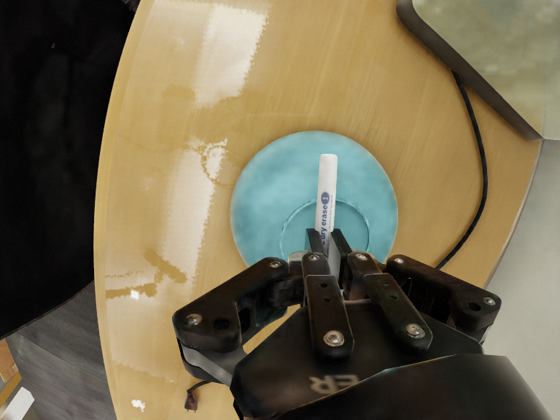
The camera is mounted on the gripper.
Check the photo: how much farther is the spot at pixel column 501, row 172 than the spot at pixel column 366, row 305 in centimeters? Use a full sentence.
The spot at pixel column 501, row 172 is more remote from the camera than the spot at pixel column 366, row 305 by 17.8 cm.
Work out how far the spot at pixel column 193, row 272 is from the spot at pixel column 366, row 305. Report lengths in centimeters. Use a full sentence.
The 3D distance between the spot at pixel column 193, row 272 and the spot at pixel column 366, row 305 comes to 24.3 cm.
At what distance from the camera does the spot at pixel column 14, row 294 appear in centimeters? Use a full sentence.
Relative to the camera, the spot at pixel column 14, row 294 sits at a depth of 21.6 cm.
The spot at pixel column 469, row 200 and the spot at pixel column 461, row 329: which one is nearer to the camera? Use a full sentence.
Of the spot at pixel column 469, row 200 and the spot at pixel column 461, row 329, the one in front from the camera's view is the spot at pixel column 461, row 329.
